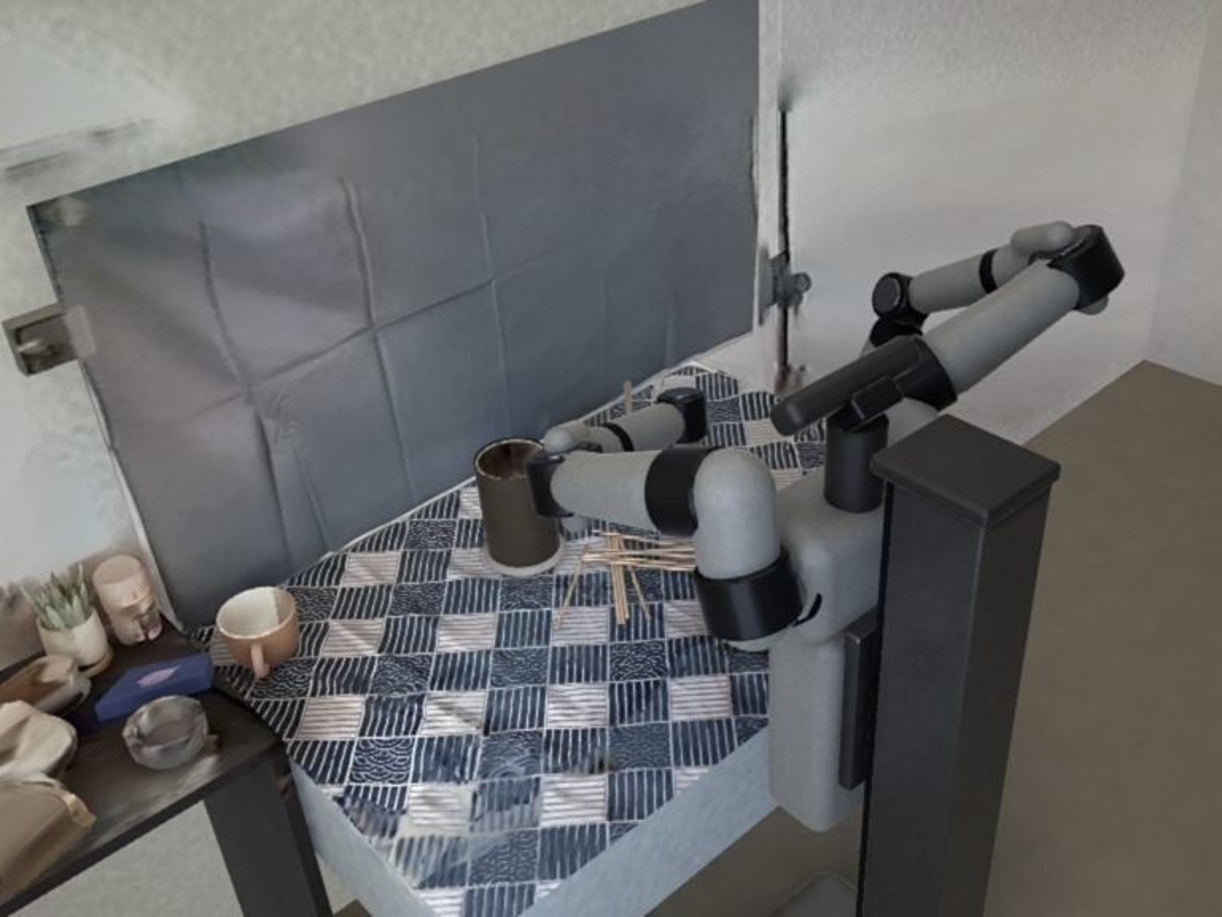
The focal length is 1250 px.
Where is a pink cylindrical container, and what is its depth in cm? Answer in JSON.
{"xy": [129, 577], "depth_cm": 157.1}
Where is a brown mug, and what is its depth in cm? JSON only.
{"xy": [263, 639], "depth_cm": 162.4}
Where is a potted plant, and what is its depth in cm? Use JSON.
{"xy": [67, 616], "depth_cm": 151.8}
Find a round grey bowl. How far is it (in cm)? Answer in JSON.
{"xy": [155, 728], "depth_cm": 147.4}
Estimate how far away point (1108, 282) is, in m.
1.368
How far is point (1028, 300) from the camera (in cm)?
136.1
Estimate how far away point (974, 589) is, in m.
1.100
